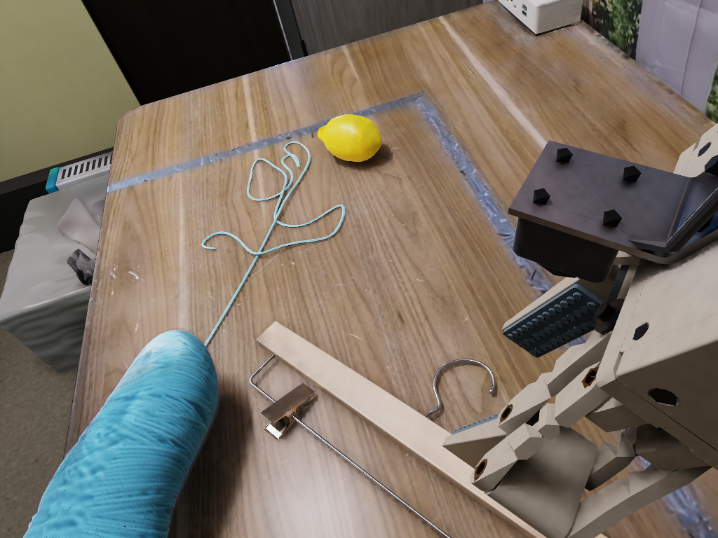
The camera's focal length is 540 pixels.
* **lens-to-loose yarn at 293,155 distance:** 723 mm
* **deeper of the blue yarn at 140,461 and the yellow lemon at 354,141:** The yellow lemon
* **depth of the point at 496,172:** 627 mm
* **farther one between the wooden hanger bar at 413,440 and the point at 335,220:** The point at 335,220
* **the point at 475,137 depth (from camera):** 678 mm
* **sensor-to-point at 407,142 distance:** 699 mm
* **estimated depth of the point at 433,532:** 389 mm
